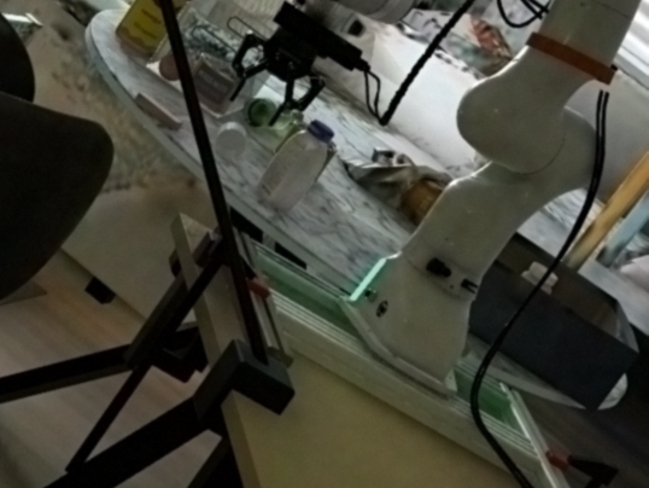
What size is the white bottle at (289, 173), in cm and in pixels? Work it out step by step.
Actual size ≈ 11.9 cm
Edge pixels: (269, 203), (316, 137)
Size in the image = √((316 - 269)² + (203 - 137)²) = 81 px
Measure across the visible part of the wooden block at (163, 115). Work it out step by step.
Actual size ≈ 8.0 cm
Edge pixels: (137, 95), (179, 128)
Size in the image = √((179 - 137)² + (128 - 95)²) = 53 px
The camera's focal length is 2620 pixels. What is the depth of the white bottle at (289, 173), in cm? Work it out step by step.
Depth = focal length · actual size / size in the image = 2620 · 11.9 / 81 = 384.9 cm
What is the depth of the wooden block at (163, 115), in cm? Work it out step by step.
Depth = focal length · actual size / size in the image = 2620 · 8.0 / 53 = 395.5 cm
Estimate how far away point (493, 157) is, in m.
3.45
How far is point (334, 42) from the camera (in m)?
3.82
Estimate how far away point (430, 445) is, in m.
3.38
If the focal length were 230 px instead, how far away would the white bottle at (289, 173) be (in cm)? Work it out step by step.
Depth = focal length · actual size / size in the image = 230 · 11.9 / 81 = 33.8 cm
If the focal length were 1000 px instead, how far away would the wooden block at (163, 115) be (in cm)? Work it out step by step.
Depth = focal length · actual size / size in the image = 1000 · 8.0 / 53 = 150.9 cm
